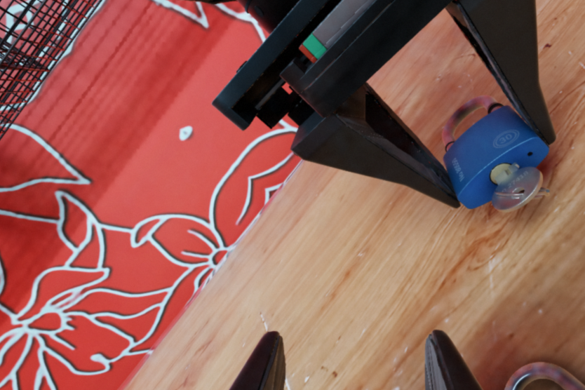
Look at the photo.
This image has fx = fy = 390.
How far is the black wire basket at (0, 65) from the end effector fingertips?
35.7 cm
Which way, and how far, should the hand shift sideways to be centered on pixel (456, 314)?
right: 4.6 cm
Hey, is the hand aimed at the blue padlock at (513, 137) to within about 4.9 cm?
no
